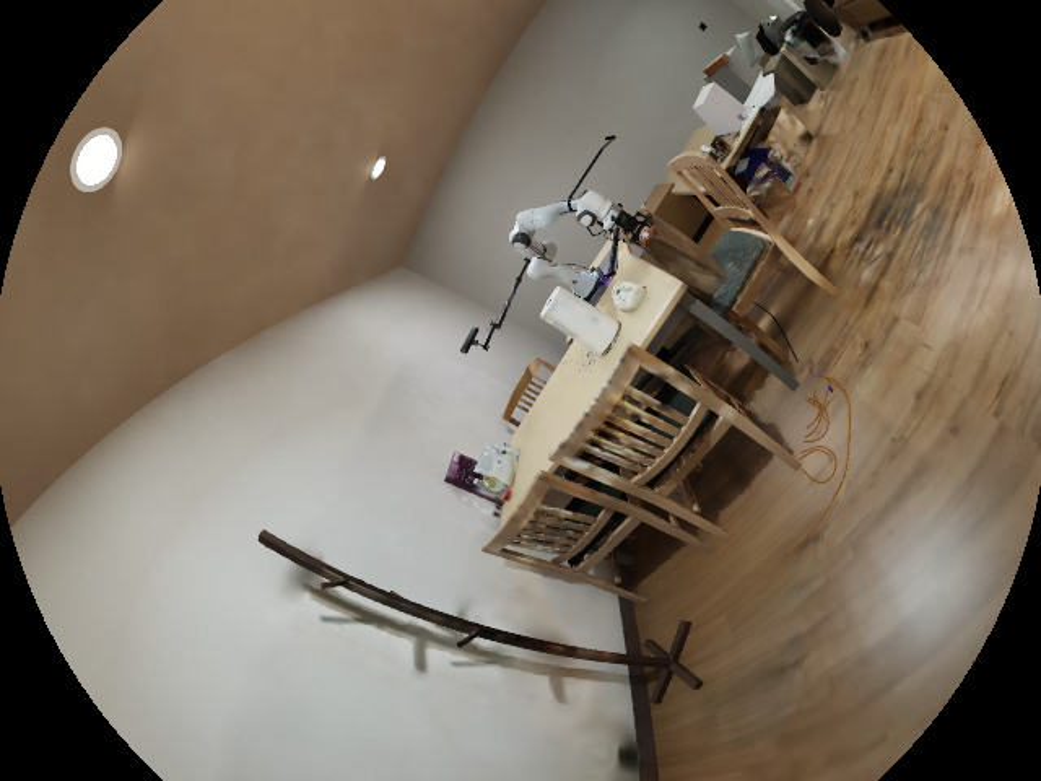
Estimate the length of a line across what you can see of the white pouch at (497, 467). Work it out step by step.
Physical span ≈ 20.7 cm
Endpoints: (478, 460), (517, 474)
Span in pixels = √((517 - 478)² + (474 - 460)²) = 41 px
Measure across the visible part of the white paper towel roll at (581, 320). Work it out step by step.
Physical span ≈ 15.4 cm
Endpoints: (571, 338), (591, 304)
Span in pixels = √((591 - 571)² + (338 - 304)²) = 39 px
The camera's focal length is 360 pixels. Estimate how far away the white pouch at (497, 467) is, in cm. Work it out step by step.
Depth = focal length × physical span / span in pixels = 360 × 20.7 / 41 = 181.8 cm
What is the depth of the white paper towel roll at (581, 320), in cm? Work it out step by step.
Depth = focal length × physical span / span in pixels = 360 × 15.4 / 39 = 142.2 cm
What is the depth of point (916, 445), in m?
0.626
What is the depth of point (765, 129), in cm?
163.7
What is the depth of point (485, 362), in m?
3.081
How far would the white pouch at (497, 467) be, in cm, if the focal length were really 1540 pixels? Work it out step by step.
Depth = focal length × physical span / span in pixels = 1540 × 20.7 / 41 = 777.5 cm
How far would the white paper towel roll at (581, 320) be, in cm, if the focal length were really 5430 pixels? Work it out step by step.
Depth = focal length × physical span / span in pixels = 5430 × 15.4 / 39 = 2144.2 cm
